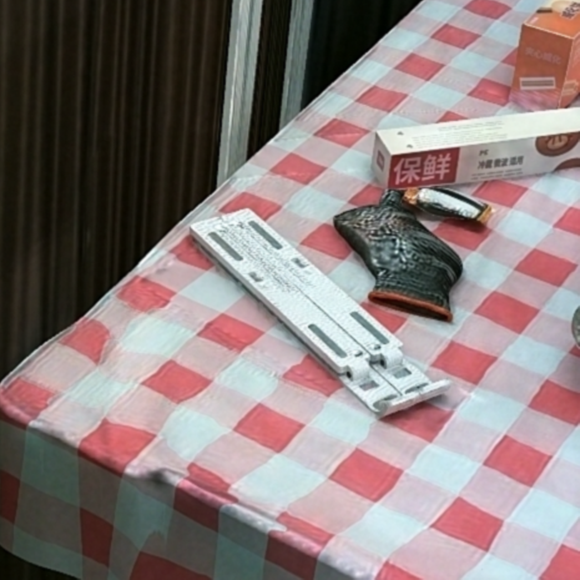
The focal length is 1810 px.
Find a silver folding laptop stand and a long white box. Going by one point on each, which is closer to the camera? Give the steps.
Silver folding laptop stand: at (361, 362), depth ≈ 135.1 cm
Long white box: at (493, 147), depth ≈ 159.1 cm
Comparison: 135.1 < 159.1
Closer to the camera: silver folding laptop stand
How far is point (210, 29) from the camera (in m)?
1.717
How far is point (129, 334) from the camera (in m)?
1.387
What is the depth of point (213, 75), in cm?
175.7
